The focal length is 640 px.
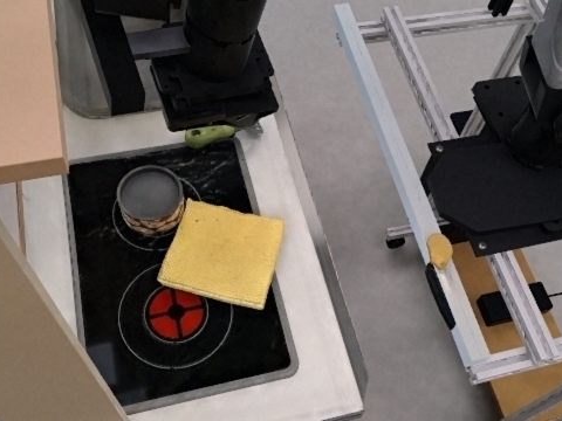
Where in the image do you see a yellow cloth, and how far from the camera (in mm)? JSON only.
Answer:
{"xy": [241, 256], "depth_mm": 631}

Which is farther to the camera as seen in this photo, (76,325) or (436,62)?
(436,62)

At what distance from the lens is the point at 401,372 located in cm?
129.4

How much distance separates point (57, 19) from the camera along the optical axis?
785 millimetres

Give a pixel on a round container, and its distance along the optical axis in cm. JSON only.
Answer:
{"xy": [157, 199], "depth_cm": 64.1}

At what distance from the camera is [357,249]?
1428 mm

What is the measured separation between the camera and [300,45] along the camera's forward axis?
172.8cm

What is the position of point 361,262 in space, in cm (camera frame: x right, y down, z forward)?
(17.9, 11.6, 141.3)

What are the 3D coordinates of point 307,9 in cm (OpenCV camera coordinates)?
(7.5, -56.9, 179.8)

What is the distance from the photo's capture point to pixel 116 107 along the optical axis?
0.480m

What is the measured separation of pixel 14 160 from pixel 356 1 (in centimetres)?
177.4

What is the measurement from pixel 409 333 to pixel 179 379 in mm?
847

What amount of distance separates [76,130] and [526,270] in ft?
3.263

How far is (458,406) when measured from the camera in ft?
4.157

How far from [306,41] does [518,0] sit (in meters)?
0.682

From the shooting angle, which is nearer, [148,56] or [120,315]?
[148,56]

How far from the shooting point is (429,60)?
5.694 ft

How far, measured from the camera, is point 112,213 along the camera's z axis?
0.659 m

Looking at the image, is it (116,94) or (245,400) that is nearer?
(116,94)
